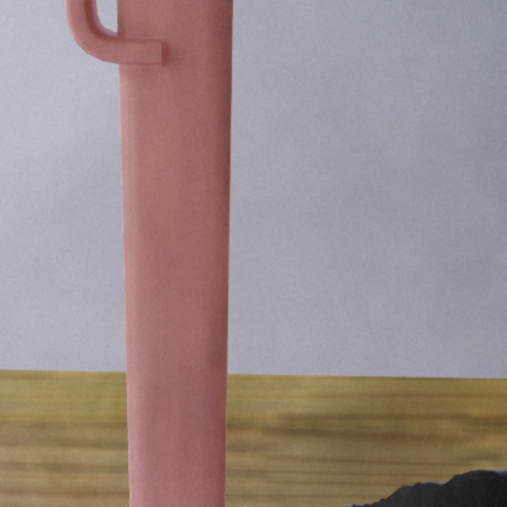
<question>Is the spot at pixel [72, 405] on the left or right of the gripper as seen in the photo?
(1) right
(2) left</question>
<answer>2</answer>
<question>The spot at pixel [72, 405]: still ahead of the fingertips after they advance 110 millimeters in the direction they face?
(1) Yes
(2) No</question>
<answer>2</answer>
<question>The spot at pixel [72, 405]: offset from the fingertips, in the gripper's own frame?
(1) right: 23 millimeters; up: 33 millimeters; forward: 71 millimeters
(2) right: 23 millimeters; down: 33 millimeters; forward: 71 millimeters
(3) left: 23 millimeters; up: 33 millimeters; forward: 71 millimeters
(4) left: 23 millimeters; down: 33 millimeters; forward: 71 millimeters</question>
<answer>4</answer>
